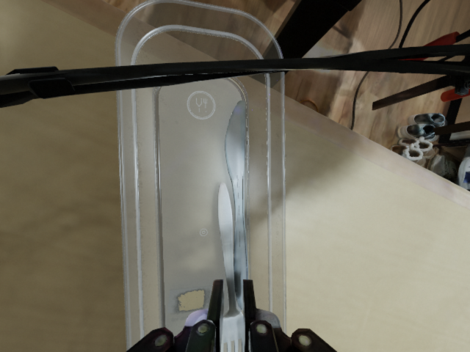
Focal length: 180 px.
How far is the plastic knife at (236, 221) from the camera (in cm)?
14.0
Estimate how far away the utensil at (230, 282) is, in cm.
14.1
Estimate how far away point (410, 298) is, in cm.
19.7
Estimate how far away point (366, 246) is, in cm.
18.2
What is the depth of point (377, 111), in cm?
112.0
